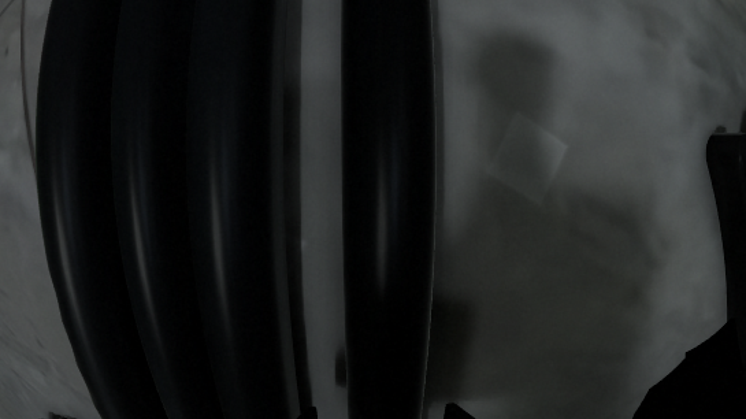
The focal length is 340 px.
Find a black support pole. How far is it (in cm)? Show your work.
Pixel: (373, 311)
Edges: (342, 201), (436, 201)
Span in the image = 436 - 342 = 94 px
Actual span ~ 2.6 cm
Depth = focal length * actual span / span in the image = 340 * 2.6 / 94 = 9.4 cm
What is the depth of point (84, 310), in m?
0.085
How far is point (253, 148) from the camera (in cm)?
9.0
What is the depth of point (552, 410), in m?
0.123
